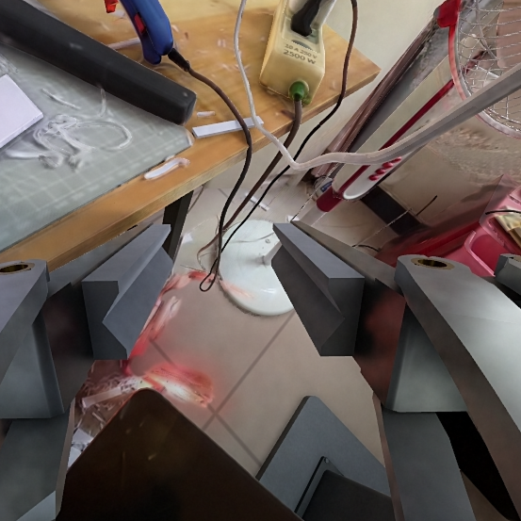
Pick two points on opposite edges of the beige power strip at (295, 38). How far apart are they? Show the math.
Physical size ≈ 5.7 cm
Edge pixels: (270, 33), (323, 45)
Size in pixels = √((323 − 270)² + (45 − 33)²) = 54 px
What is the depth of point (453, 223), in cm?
83.7
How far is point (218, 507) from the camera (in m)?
0.342
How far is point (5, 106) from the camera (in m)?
0.156
